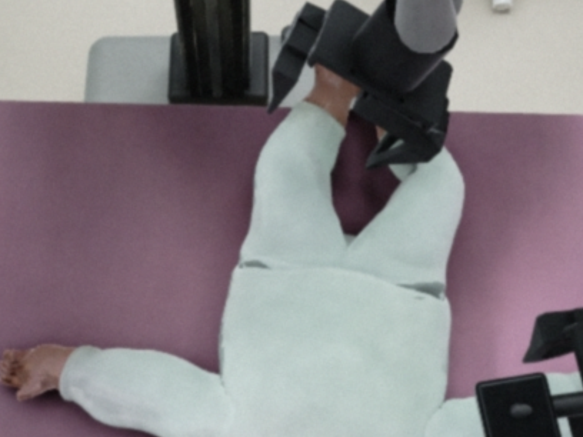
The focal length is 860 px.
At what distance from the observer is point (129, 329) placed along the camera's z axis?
70.4 cm

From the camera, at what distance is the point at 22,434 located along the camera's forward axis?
66.6cm

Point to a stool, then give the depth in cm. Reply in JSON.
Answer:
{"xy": [505, 2], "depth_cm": 172.1}

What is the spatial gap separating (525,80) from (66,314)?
1.216 m

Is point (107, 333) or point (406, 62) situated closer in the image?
point (406, 62)

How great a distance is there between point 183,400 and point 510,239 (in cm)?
31.0

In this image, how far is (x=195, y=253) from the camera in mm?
733

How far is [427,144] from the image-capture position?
2.078 feet

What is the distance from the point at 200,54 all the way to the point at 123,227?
1.869ft

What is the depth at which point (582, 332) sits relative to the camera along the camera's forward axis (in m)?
0.567

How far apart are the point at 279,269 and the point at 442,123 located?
0.165 m

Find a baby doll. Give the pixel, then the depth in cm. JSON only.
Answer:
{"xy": [373, 320], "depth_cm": 65.4}

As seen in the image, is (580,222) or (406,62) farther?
(580,222)

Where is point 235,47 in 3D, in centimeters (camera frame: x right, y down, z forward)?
(-8.0, -23.9, 121.5)

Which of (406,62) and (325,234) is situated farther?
(325,234)

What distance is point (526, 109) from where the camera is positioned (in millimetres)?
1666

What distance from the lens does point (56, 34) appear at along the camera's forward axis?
5.580 ft

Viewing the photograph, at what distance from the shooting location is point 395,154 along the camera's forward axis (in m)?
0.658

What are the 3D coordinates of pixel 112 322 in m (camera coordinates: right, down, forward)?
(-0.149, 0.086, 0.706)
